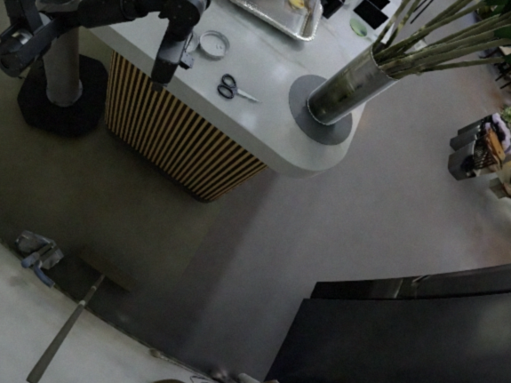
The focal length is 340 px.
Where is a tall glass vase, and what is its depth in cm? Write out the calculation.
Location: (337, 90)
Opposite edges: (341, 68), (364, 103)
Size in the image = √((364 − 341)² + (103 − 68)²) = 42 px
True size ≈ 11.6 cm
Distance = focal length × true size / size in the image = 340 × 11.6 / 42 = 93.9 cm
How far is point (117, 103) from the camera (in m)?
1.393
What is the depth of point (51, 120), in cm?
157.0
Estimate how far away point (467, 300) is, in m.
1.002
